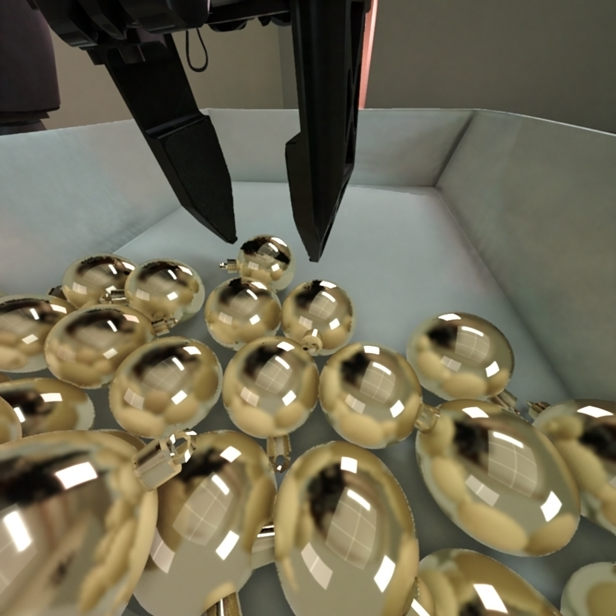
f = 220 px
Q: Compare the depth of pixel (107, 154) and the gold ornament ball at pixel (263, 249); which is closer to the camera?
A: the gold ornament ball at pixel (263, 249)
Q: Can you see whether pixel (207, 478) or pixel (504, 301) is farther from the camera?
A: pixel (504, 301)
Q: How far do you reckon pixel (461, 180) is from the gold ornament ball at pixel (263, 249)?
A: about 0.190 m
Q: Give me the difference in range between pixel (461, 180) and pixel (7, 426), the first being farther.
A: about 0.141 m
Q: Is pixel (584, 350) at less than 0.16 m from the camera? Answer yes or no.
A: yes
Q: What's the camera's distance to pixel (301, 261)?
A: about 0.143 m
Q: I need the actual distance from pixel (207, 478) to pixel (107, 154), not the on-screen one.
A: about 0.212 m
